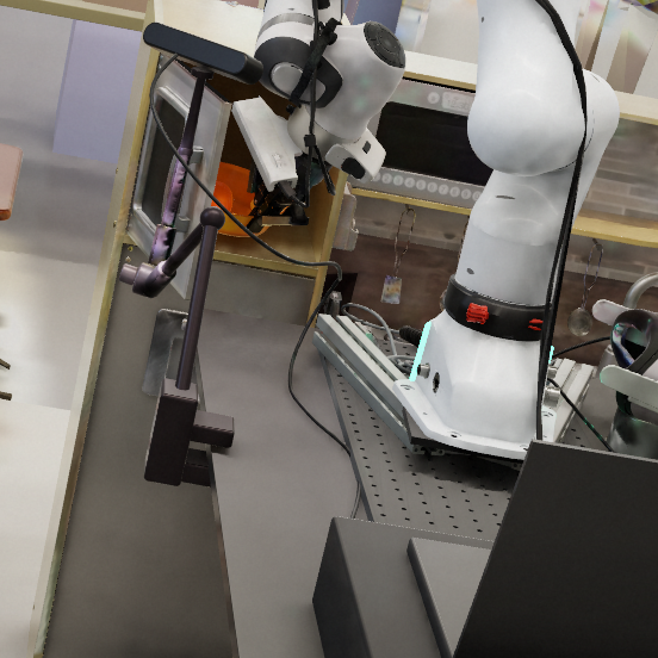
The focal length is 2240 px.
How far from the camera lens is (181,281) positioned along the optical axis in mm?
2698

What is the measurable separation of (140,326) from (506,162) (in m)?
0.778

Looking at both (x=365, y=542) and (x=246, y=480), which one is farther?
(x=246, y=480)

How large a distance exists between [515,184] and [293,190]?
37.4cm

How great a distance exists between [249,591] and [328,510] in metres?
0.241

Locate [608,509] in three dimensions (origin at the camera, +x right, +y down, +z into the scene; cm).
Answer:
(20.7, 13.4, 166.7)

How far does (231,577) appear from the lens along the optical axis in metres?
2.066

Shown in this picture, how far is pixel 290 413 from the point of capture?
8.253 ft

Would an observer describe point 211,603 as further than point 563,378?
Yes

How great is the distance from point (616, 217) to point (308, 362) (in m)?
0.785

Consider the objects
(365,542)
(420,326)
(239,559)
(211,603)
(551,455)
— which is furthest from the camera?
(420,326)

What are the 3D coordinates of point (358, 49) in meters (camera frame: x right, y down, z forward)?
(0.035, -0.336, 2.690)

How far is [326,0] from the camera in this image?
270.4cm

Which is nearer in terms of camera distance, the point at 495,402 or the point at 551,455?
the point at 551,455

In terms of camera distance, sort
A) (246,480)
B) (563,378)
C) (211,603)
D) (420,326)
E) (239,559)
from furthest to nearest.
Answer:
1. (420,326)
2. (211,603)
3. (563,378)
4. (246,480)
5. (239,559)

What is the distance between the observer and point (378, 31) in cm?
271.2

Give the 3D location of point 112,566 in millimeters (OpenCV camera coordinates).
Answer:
(-294, 323, 3052)

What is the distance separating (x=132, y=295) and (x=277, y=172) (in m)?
0.312

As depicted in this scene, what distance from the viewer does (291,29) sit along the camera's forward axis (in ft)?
8.832

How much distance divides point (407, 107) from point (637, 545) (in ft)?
4.969

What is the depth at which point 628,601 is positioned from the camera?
1719 millimetres

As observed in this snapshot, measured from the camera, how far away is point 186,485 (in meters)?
3.021

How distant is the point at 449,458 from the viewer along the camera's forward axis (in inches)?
96.65
